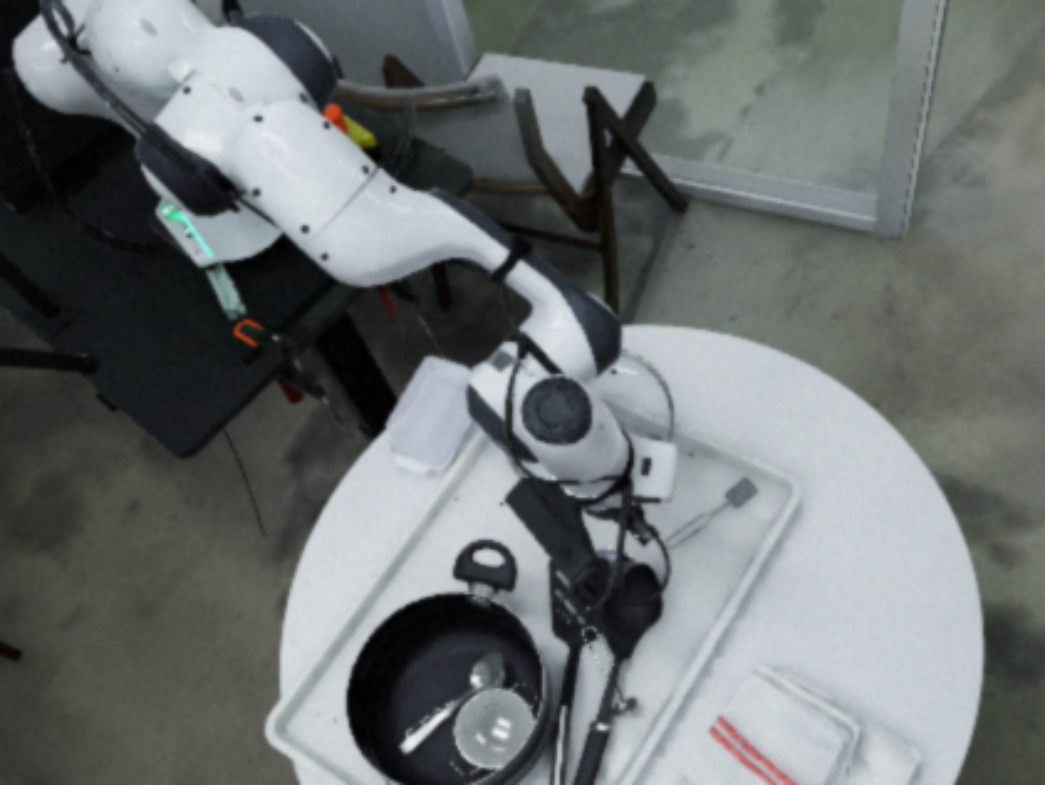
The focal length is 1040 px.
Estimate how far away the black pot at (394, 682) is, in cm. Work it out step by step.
Physical span ~ 25.6 cm
Edges: (347, 724), (546, 663)
Span in the image = sqrt((546 - 347)**2 + (724 - 663)**2) = 208 px
Distance = focal length * physical span / span in the image = 1040 * 25.6 / 208 = 128.0 cm
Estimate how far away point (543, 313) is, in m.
1.070
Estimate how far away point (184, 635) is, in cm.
226.7
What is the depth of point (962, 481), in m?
2.108
